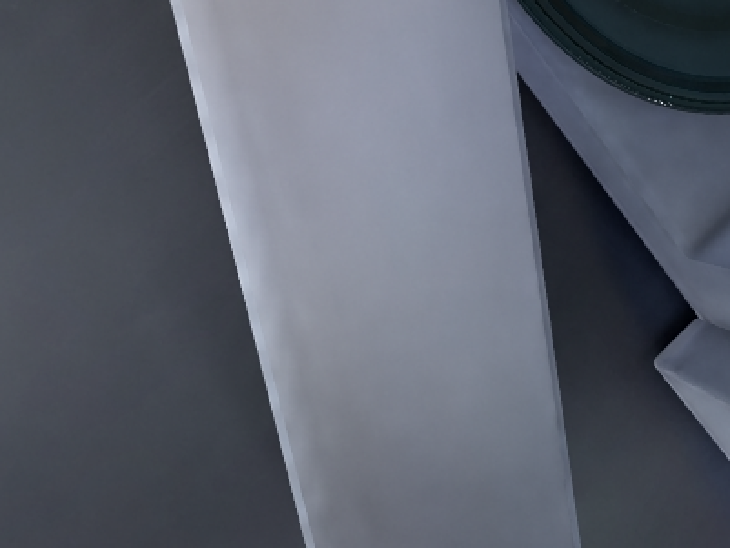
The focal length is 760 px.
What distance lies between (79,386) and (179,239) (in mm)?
77

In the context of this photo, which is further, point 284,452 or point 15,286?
point 15,286

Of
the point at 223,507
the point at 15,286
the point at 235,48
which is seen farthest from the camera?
the point at 223,507

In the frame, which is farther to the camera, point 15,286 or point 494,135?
point 15,286

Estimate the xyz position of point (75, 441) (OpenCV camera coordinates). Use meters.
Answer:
(-0.124, 0.073, 0.344)

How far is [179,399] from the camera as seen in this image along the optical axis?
35.0 cm

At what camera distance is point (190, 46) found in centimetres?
8.0

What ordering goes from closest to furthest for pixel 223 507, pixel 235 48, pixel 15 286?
pixel 235 48, pixel 15 286, pixel 223 507

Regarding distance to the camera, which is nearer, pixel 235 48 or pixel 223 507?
pixel 235 48

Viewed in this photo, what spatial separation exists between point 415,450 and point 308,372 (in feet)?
0.055

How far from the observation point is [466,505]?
0.094 meters

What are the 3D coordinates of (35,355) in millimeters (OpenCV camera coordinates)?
(-136, 35, 336)

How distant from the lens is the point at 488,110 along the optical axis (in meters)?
0.086

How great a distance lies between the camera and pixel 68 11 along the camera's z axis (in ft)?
1.041

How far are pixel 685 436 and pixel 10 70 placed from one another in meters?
0.368

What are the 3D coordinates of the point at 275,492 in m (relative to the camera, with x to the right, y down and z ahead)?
(-0.042, 0.105, 0.365)

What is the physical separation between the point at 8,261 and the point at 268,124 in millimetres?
280

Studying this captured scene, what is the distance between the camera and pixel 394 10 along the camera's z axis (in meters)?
0.082

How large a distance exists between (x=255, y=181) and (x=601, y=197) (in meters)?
0.319

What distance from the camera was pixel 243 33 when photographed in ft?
0.261

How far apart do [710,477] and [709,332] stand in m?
0.111

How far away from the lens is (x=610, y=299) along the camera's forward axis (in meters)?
0.382

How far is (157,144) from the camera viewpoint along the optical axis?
0.331m
